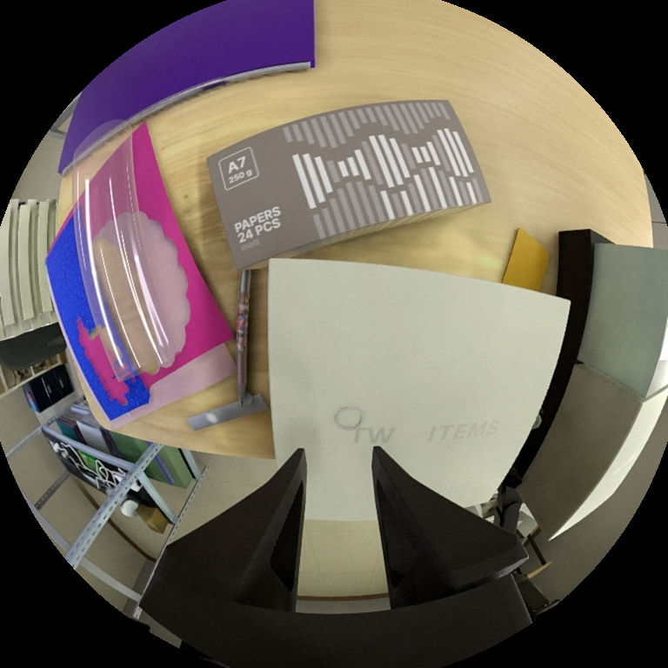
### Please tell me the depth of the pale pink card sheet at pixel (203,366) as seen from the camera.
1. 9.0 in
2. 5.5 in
1

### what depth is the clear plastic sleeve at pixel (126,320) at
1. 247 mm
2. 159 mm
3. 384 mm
2

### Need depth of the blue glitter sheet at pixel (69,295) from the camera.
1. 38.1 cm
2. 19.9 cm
2

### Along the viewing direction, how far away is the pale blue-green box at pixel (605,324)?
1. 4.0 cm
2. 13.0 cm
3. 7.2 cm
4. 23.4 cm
2

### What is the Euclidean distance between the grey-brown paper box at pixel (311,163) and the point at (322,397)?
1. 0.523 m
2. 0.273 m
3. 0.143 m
3

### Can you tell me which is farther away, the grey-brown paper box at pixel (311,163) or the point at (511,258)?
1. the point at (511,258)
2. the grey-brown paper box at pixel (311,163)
1

